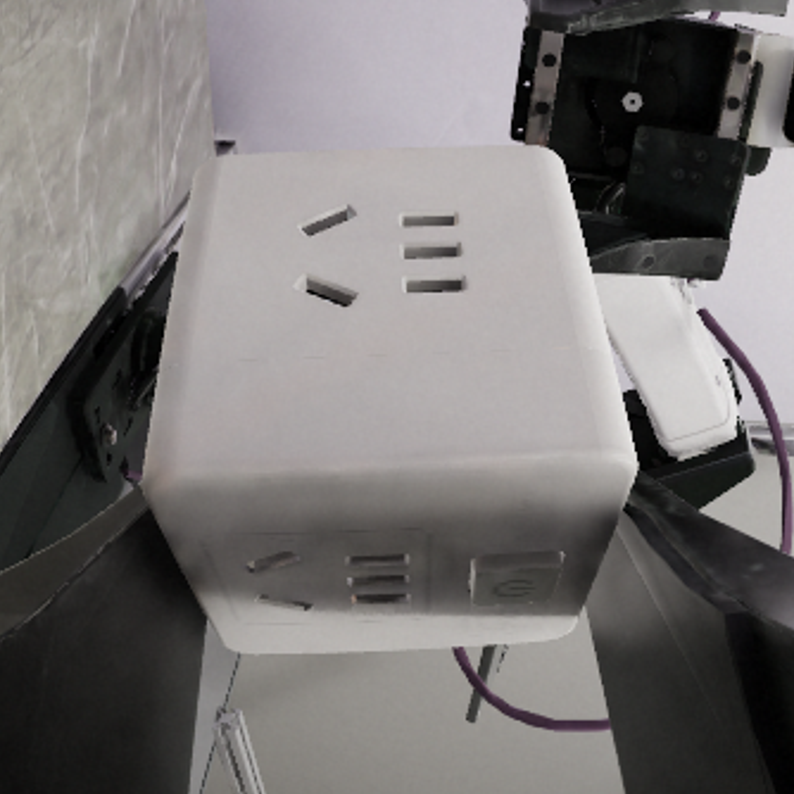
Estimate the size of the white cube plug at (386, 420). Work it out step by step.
True size ≈ 7.9 cm
Edges: (376, 147), (395, 650)
Size in pixels = √((395 - 376)² + (650 - 147)²) = 503 px
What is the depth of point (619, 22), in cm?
26.5
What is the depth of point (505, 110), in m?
0.796
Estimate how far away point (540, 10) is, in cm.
25.3
